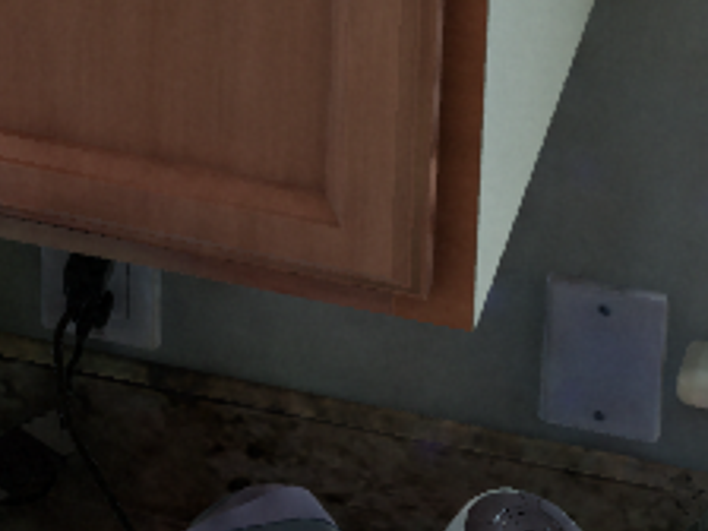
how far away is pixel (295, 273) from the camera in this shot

approximately 4.09 m

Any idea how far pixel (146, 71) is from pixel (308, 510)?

approximately 0.24 m

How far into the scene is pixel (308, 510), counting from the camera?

approximately 4.07 m

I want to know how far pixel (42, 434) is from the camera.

approximately 4.59 m

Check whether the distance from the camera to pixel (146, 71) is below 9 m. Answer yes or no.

yes

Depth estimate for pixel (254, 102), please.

approximately 4.02 m

